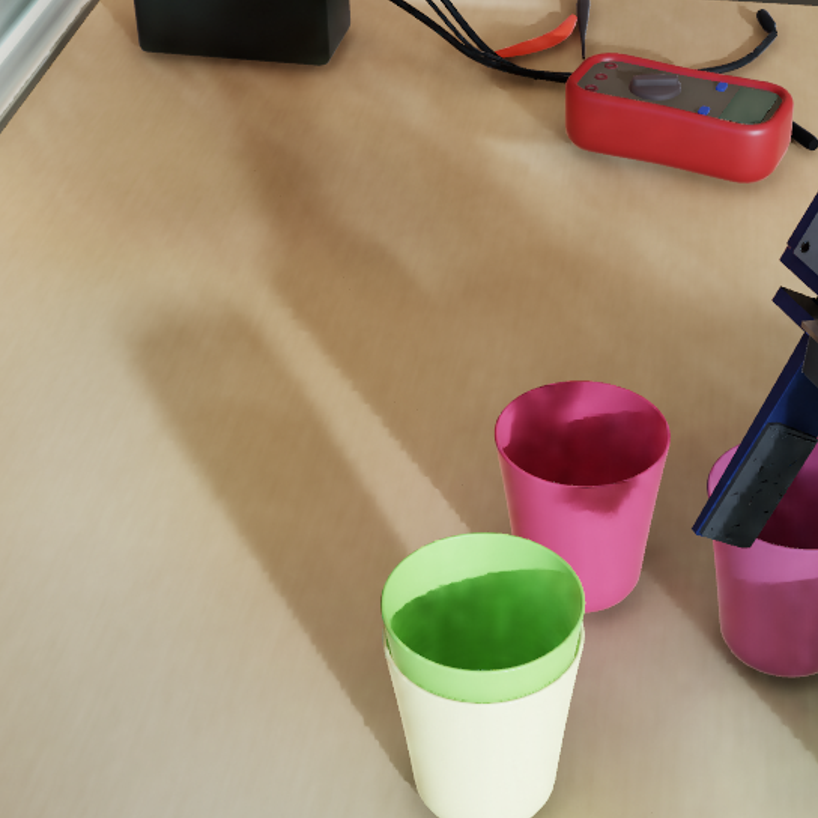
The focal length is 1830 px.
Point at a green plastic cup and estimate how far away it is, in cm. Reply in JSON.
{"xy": [483, 642], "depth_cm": 74.3}
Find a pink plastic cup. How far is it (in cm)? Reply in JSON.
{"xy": [609, 433], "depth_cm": 84.1}
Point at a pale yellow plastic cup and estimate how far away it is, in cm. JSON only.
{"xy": [478, 766], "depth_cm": 69.1}
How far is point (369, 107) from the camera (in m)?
1.249
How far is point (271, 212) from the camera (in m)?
1.132
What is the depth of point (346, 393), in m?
0.974
